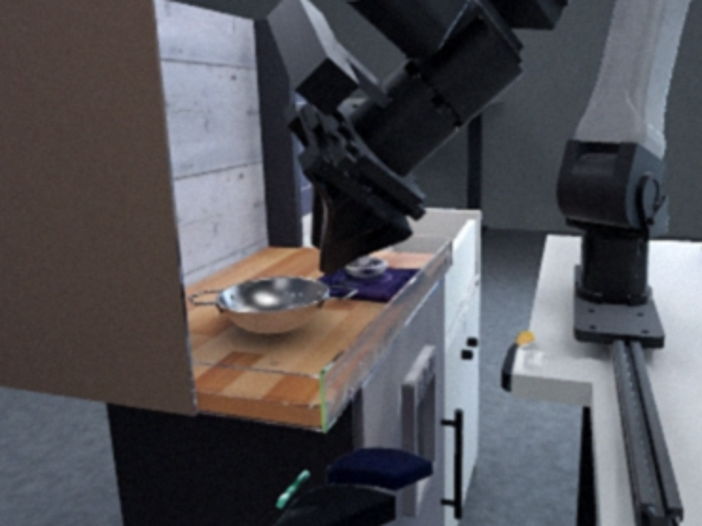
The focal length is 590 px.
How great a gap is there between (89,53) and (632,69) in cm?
41.8

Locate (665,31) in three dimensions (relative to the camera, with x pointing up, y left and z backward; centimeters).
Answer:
(19.9, -27.0, -47.4)

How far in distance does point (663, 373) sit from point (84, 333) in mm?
434

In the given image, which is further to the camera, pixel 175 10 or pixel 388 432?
pixel 175 10

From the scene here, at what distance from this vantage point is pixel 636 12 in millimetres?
478

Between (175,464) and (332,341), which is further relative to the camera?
(175,464)

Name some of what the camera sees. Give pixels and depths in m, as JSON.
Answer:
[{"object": "silver metal container", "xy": [265, 299], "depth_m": 0.575}]

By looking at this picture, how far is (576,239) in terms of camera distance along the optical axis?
2.824 feet

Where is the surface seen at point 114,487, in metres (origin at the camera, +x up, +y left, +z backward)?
(-0.432, 0.455, -1.217)

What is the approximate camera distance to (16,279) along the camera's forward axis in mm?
453

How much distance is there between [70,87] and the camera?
1.285 feet

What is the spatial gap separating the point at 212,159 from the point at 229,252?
0.387 ft

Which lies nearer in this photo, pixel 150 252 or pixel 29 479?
pixel 150 252

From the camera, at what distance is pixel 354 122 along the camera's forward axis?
37.8 centimetres

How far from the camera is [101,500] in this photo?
118.1 centimetres

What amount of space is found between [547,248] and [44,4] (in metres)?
0.66

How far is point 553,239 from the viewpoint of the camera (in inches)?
34.09

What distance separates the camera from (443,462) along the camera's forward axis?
32.37 inches
